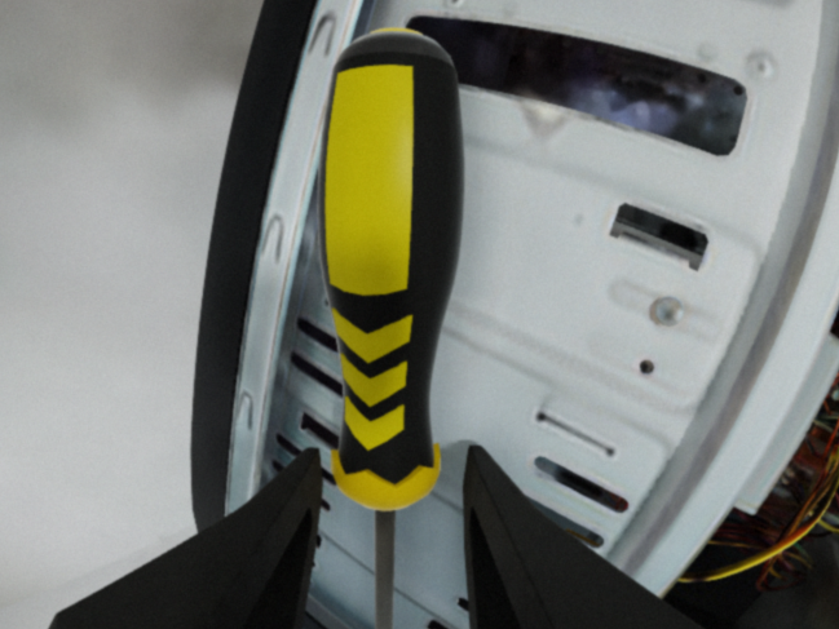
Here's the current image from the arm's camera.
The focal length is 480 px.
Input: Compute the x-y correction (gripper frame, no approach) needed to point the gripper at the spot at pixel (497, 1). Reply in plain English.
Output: The in-plane displacement from the gripper axis to the spot at pixel (497, 1) amounts to 0.9 inches right and 4.2 inches up.
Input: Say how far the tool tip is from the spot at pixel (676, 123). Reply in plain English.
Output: The Euclidean distance from the gripper fingertips to the spot at pixel (676, 123) is 6.5 inches.
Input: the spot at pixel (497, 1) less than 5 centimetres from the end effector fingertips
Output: no
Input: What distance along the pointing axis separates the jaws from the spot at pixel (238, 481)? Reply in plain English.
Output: The fingertips would draw even with the spot at pixel (238, 481) after a forward move of 1.0 inches.
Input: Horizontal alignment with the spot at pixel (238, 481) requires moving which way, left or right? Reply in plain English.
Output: To reach the spot at pixel (238, 481), the hand has to go left.
